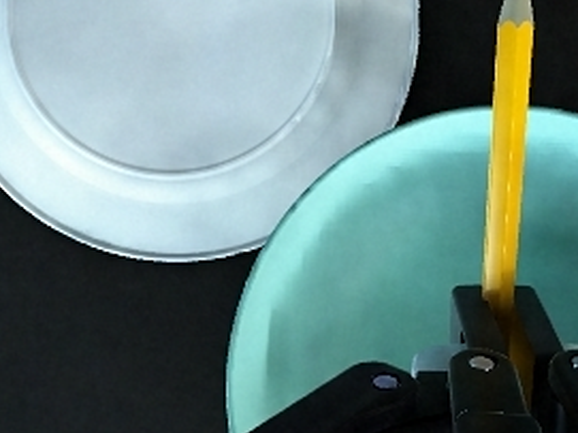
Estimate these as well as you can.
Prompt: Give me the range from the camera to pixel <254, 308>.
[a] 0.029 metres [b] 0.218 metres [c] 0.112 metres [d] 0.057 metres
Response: b

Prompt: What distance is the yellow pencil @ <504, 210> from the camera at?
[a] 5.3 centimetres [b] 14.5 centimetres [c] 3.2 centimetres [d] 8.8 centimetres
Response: b

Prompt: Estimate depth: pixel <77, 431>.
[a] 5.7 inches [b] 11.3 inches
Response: b

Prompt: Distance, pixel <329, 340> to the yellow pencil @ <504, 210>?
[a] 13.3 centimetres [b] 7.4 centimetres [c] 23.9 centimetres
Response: a

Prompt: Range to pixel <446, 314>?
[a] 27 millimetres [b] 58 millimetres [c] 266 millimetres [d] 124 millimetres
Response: c

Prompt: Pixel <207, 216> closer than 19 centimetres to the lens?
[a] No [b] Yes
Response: a

